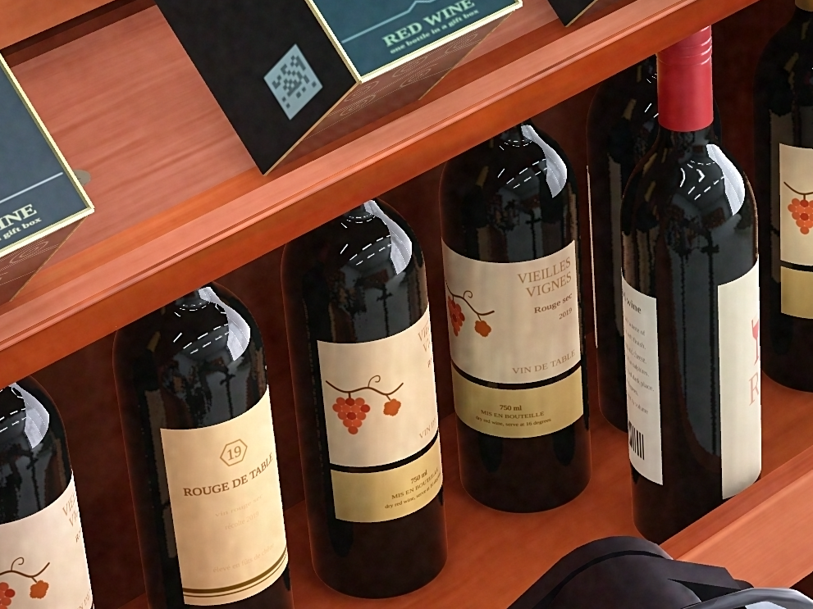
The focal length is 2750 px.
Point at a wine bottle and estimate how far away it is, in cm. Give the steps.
Pixel: (537, 383)
Opposite edges: (447, 321), (584, 312)
Size in pixels = √((584 - 447)² + (321 - 312)²) = 137 px
Physical size ≈ 7.3 cm
Depth = focal length · physical size / size in pixels = 2750 · 7.3 / 137 = 146.5 cm
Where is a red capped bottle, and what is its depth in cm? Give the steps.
Pixel: (715, 454)
Opposite edges: (622, 287), (758, 283)
Size in pixels = √((758 - 622)² + (287 - 283)²) = 136 px
Physical size ≈ 7.0 cm
Depth = focal length · physical size / size in pixels = 2750 · 7.0 / 136 = 141.5 cm
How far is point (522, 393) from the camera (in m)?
1.48
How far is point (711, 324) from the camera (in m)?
1.40
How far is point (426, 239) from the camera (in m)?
1.55
